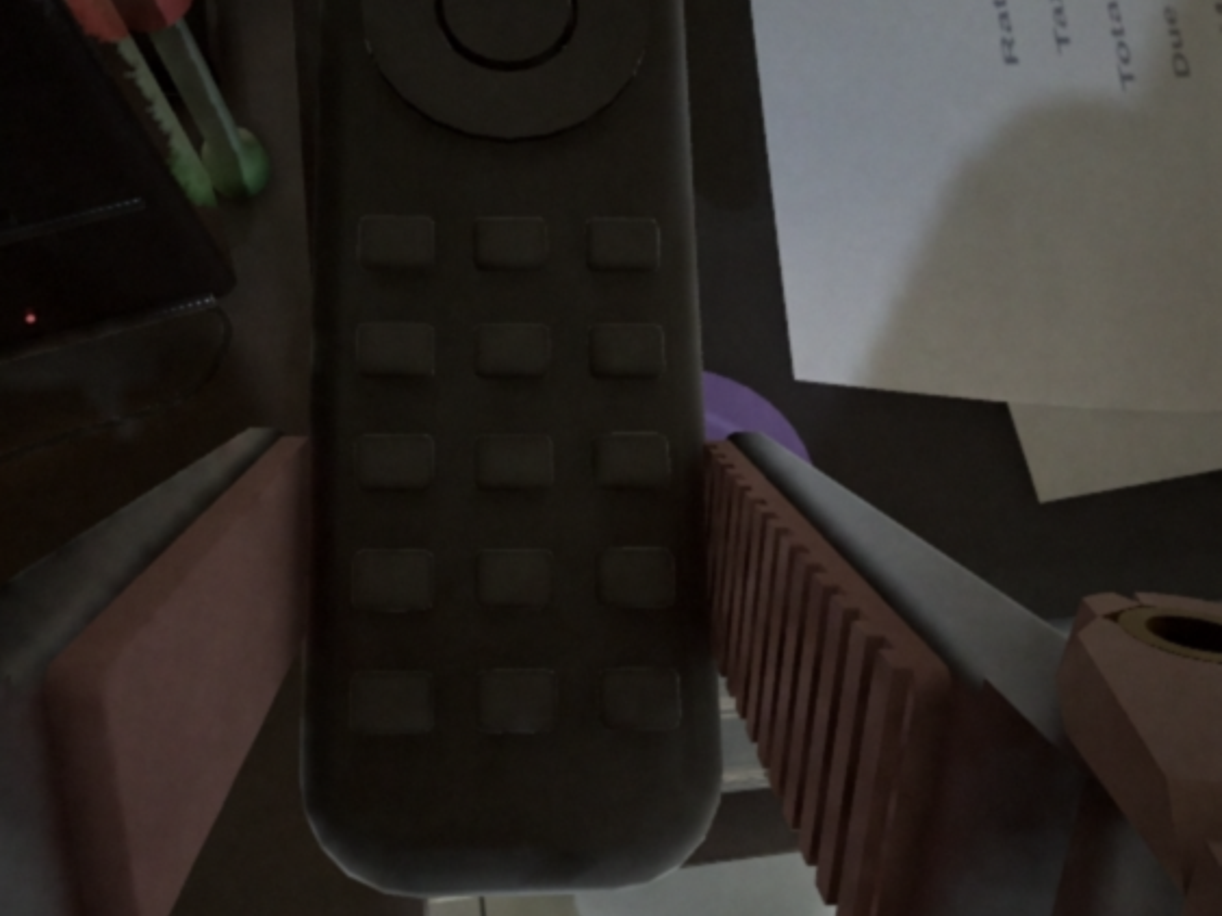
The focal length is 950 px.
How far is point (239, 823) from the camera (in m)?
0.368
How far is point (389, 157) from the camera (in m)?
0.102
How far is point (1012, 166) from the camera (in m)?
0.165
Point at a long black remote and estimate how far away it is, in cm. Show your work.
Position in the image: (545, 179)
Edge pixels: (310, 385), (703, 385)
Size in pixels = 703 - 310 = 393 px
Real size ~ 4.2 cm
Depth = focal length * real size / size in pixels = 950 * 4.2 / 393 = 10.2 cm
